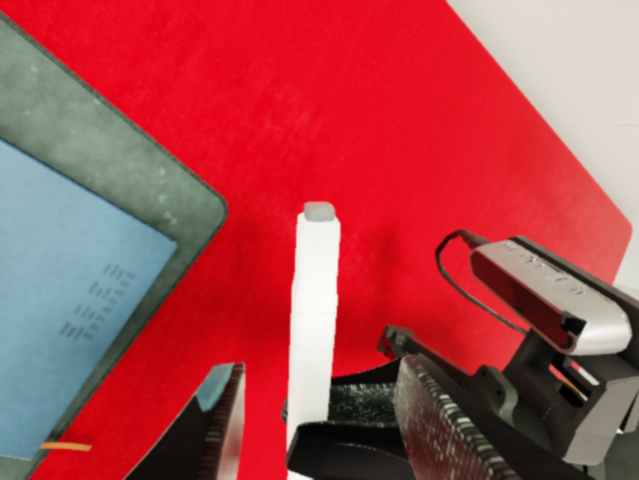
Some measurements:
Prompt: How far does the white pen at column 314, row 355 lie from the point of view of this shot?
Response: 0.14m.

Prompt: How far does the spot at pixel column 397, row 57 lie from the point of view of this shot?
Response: 0.34m.

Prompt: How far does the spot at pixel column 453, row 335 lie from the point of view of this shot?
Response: 0.49m.

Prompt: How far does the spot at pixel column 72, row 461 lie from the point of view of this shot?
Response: 0.26m.

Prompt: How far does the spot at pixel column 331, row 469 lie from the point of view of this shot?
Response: 0.16m.

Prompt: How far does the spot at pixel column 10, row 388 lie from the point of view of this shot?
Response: 0.21m.

